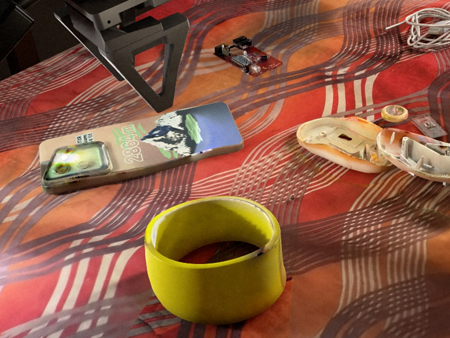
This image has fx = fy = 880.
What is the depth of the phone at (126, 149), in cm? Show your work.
True size ≈ 17.1 cm
Edge pixels: (40, 169), (236, 126)
Apparent size = sqrt((236 - 40)^2 + (169 - 126)^2) = 201 px
Distance from the camera = focal length * true size / apparent size = 880 * 17.1 / 201 = 74.9 cm
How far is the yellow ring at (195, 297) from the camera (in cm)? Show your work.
True size ≈ 9.1 cm
Edge pixels: (147, 269), (281, 252)
Apparent size = sqrt((281 - 147)^2 + (269 - 252)^2) = 135 px
Distance from the camera = focal length * true size / apparent size = 880 * 9.1 / 135 = 59.3 cm
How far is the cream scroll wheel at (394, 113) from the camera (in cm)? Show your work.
True size ≈ 2.4 cm
Edge pixels: (381, 113), (408, 113)
Apparent size = 408 - 381 = 27 px
Distance from the camera = focal length * true size / apparent size = 880 * 2.4 / 27 = 78.2 cm
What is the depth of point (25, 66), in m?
2.296
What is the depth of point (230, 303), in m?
0.580
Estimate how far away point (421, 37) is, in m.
0.894
